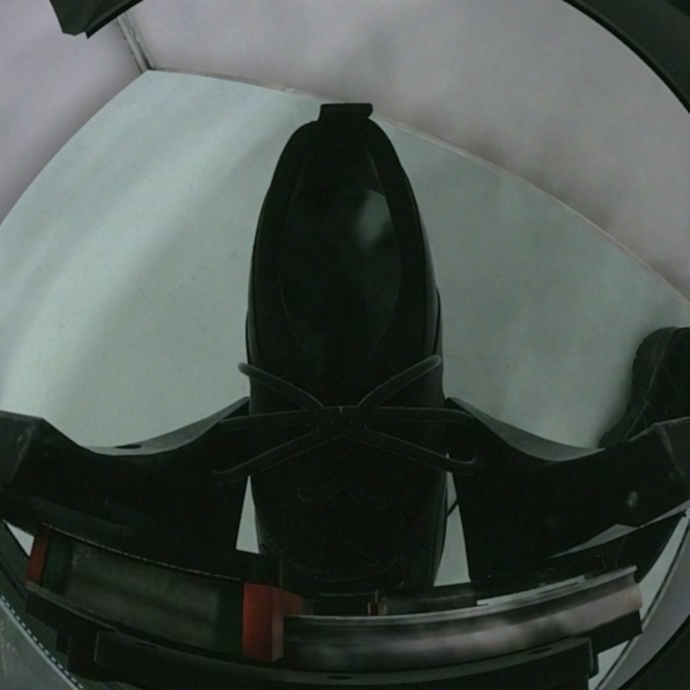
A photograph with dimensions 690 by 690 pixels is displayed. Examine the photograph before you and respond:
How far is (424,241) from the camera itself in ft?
0.427

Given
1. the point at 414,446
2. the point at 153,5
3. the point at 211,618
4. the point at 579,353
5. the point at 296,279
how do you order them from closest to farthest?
the point at 211,618
the point at 414,446
the point at 296,279
the point at 579,353
the point at 153,5

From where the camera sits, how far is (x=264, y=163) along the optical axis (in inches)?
14.75

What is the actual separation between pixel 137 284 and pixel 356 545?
348mm

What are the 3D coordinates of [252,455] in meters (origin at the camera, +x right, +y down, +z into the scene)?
(-0.036, 0.042, 0.129)

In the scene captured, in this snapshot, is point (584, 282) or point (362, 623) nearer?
point (362, 623)

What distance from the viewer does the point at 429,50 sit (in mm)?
288

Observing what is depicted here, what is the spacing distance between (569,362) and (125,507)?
1.171 feet

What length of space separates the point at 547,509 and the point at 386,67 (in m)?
0.464

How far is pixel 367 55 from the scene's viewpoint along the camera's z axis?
0.331 m

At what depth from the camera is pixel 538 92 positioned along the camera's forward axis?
0.261 metres

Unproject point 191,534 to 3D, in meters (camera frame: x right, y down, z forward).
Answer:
(-0.043, 0.053, 0.083)

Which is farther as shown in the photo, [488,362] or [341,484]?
[488,362]

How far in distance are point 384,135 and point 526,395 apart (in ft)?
0.872

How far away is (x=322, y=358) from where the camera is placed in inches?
6.95

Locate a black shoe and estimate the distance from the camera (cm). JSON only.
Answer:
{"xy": [362, 263], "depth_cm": 17.6}

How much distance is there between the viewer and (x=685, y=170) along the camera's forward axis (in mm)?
209

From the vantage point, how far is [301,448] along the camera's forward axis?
0.286 feet
